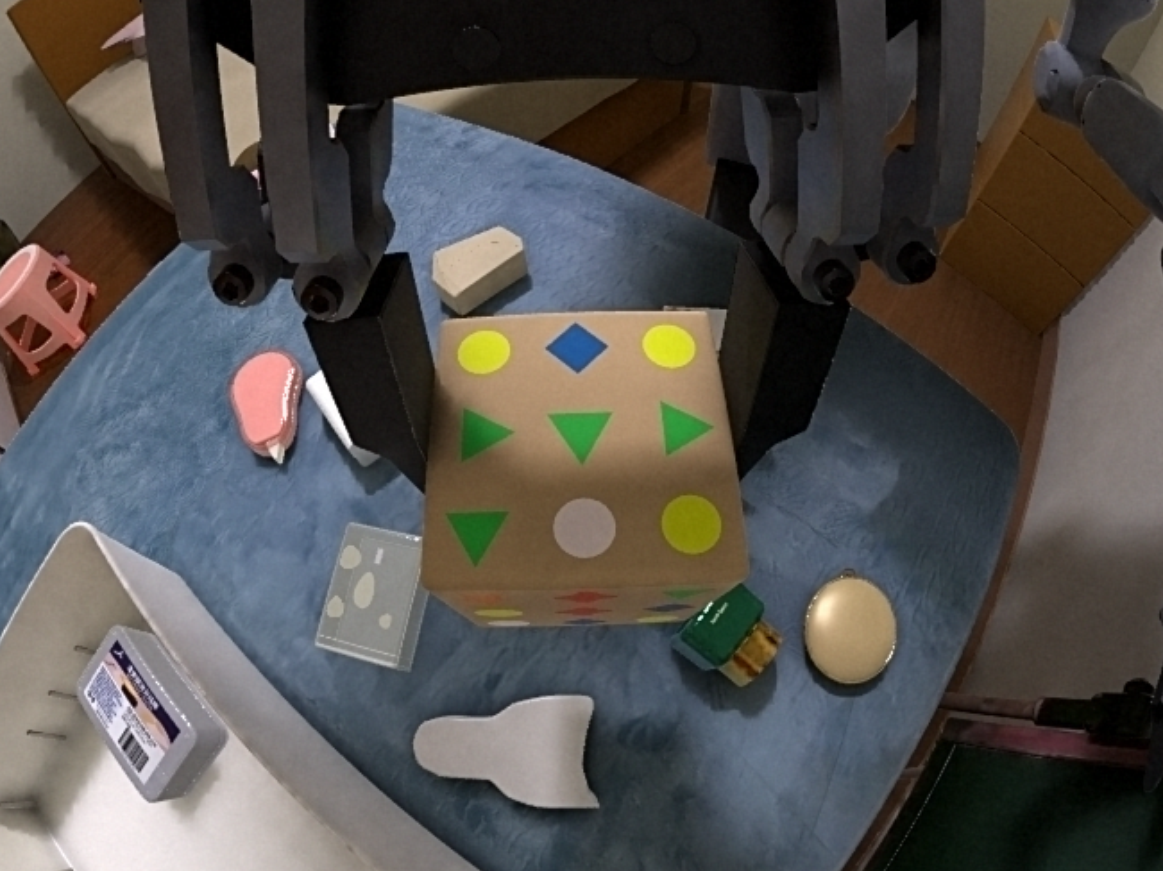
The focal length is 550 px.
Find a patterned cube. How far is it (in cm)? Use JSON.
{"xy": [630, 480], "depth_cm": 9.3}
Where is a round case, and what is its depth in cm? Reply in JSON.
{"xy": [856, 625], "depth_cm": 24.3}
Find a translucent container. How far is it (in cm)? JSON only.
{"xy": [362, 594], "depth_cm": 25.0}
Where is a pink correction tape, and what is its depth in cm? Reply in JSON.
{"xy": [260, 424], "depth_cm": 30.3}
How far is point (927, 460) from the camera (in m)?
0.293
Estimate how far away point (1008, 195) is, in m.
0.943
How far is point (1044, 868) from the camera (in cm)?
19.6
